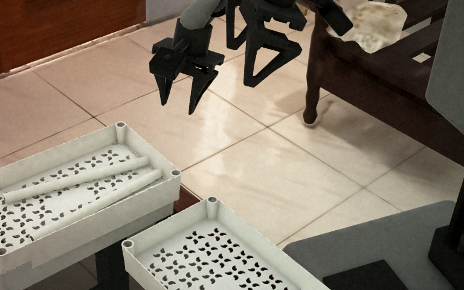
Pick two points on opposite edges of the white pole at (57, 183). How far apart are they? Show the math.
Physical size: about 24.9 cm
Endpoints: (4, 198), (149, 159)
Apparent size = sqrt((149 - 4)^2 + (198 - 159)^2) = 150 px
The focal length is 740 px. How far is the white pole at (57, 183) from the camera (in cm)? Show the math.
Depth = focal length * physical size / apparent size = 740 * 24.9 / 150 = 122.8 cm
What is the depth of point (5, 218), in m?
1.167
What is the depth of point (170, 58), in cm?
106.9
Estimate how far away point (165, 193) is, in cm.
121.2
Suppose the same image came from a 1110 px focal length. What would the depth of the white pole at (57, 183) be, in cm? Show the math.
Depth = focal length * physical size / apparent size = 1110 * 24.9 / 150 = 184.3 cm
